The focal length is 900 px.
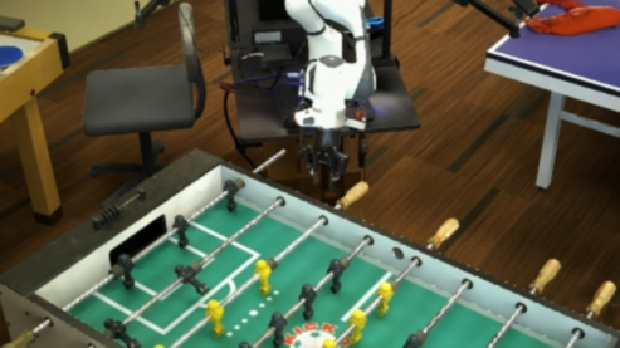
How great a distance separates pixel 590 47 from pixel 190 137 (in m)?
1.919

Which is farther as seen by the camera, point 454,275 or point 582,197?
point 582,197

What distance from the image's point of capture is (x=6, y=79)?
3289 mm

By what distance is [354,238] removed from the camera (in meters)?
2.438

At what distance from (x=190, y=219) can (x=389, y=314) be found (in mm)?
612

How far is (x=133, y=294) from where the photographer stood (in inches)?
92.45

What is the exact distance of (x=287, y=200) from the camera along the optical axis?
8.314ft

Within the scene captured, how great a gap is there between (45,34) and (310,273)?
68.91 inches

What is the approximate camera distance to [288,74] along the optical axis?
3.095 meters

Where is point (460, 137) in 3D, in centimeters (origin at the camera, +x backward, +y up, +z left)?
(-433.0, 17.7, -73.2)

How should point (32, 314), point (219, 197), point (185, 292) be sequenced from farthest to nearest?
point (219, 197) > point (185, 292) > point (32, 314)

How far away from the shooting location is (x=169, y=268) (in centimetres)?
243.2

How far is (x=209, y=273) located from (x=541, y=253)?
1707mm

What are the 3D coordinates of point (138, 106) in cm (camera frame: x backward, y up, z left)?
(-363.9, 27.3, 68.6)

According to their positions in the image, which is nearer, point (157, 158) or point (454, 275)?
point (454, 275)

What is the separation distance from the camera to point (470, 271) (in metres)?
2.241

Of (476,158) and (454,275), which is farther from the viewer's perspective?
(476,158)

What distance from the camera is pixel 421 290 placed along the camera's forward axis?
234.6 centimetres

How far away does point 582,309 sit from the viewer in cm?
334.3

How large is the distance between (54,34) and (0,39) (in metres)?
0.212

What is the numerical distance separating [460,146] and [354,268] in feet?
6.488

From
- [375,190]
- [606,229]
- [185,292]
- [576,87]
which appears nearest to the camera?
[185,292]

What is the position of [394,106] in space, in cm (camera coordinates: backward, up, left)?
(-306.2, 23.2, -28.8)
